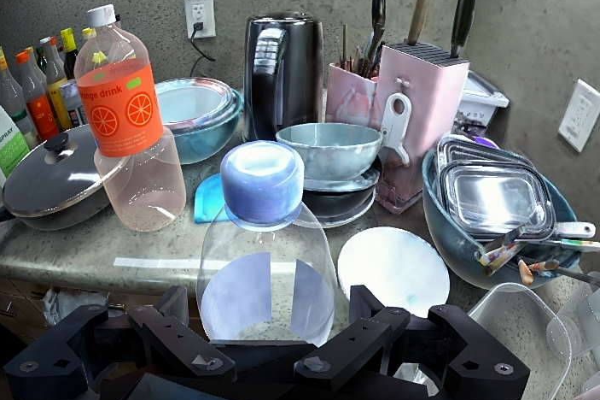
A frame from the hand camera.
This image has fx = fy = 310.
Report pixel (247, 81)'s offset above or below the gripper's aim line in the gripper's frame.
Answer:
9.8 inches up
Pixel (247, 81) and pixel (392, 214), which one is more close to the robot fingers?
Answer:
pixel (392, 214)
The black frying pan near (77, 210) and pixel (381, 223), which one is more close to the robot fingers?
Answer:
pixel (381, 223)
